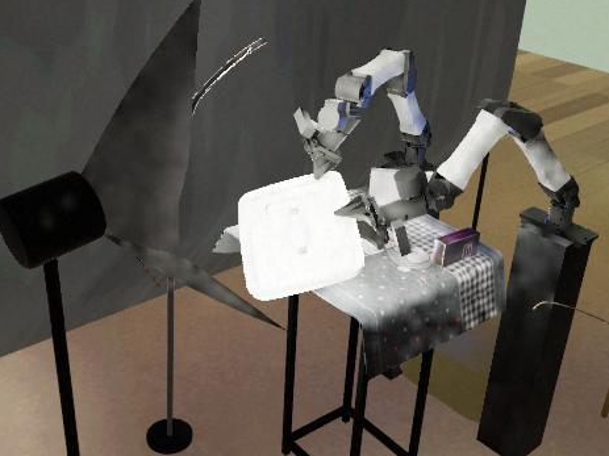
Query: Find the depth of the white storage box lid at (x=304, y=230). (in feet)
Result: In camera coordinates, the white storage box lid at (x=304, y=230) has a depth of 6.0 feet.
Query: Which sits closer to the camera, point (x=541, y=346) or the small dark box at (x=445, y=245), in this frame?
Result: Looking at point (x=541, y=346) and the small dark box at (x=445, y=245), the camera sits closer to the small dark box at (x=445, y=245).
Query: How far does point (x=492, y=308) lie from the point of view of this shot? (in feet)
Result: The image puts point (x=492, y=308) at a depth of 6.2 feet.
Query: Hey, which is nearer the camera, point (x=186, y=266) or point (x=568, y=225)?
Result: Comparing point (x=186, y=266) with point (x=568, y=225), the nearer to the camera is point (x=186, y=266).
Query: Point (x=578, y=203) — depth? (in feet)
Result: Point (x=578, y=203) sits 6.4 feet from the camera.
Query: Which is the closer of the two, point (x=449, y=262) or point (x=194, y=9)?
Result: Looking at point (x=449, y=262) and point (x=194, y=9), what sits nearer the lens is point (x=194, y=9).
Query: If I drew a straight line from the white storage box lid at (x=304, y=230) to the small dark box at (x=445, y=245), how long would it be? (in feet)
Result: Measured point to point, the white storage box lid at (x=304, y=230) and the small dark box at (x=445, y=245) are 1.1 feet apart.
